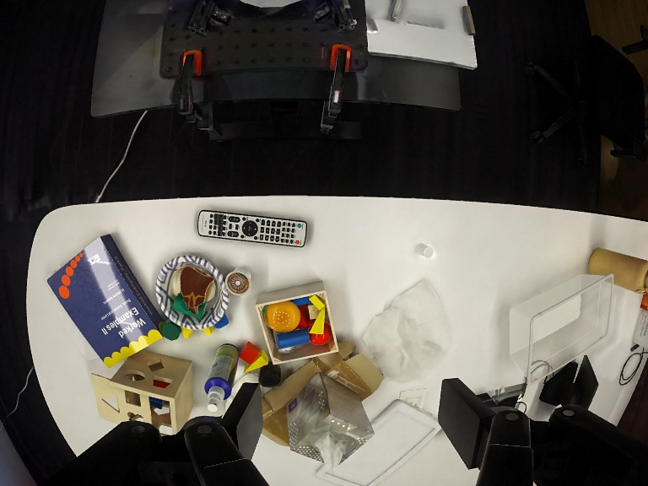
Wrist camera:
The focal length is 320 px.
Prompt: If you measured straight from the tissue box @ [319, 419] to the remote control @ [282, 227] with a ruler, what would you get?
Response: ~13.8 inches.

Prompt: Can you tell if the crumpled sheet @ [402, 349] is more than 20 inches away from the camera? Write 1 for yes and 0 for no.
Response: 1

Prompt: Say which is nearer to the lens: the point at [442, 7] or the point at [73, 42].
Response: The point at [442, 7].

Prompt: What's the range from the camera to the tissue box @ [319, 419]?
Response: ~19.4 inches.

Prompt: Compare the chair @ [615, 96] with the blue book @ [96, 286]: which one is closer to the camera?
Response: The blue book.

Prompt: How far apart are the patterned paper bowl @ [213, 310] and the blue book @ [96, 286] in real space, point to point?
Response: ~10.1 inches.

